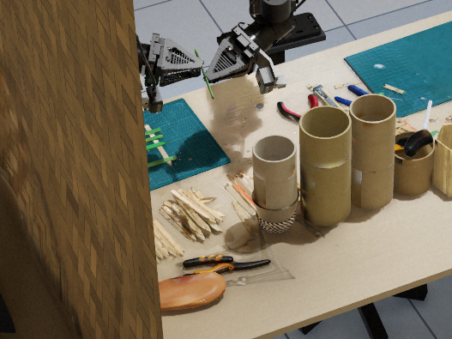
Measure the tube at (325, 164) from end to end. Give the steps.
True span ≈ 23.2 cm
Opposite edges: (325, 105), (325, 225)
Span in the image = 225 − 105 = 120 px
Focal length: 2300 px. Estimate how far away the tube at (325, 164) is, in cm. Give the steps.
Depth = focal length × true span / span in the image = 2300 × 23.2 / 120 = 444.7 cm
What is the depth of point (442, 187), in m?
4.36
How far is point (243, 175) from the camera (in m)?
4.39
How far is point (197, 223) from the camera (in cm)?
428.1
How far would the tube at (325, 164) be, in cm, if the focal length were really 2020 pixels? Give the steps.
Depth = focal length × true span / span in the image = 2020 × 23.2 / 120 = 390.5 cm
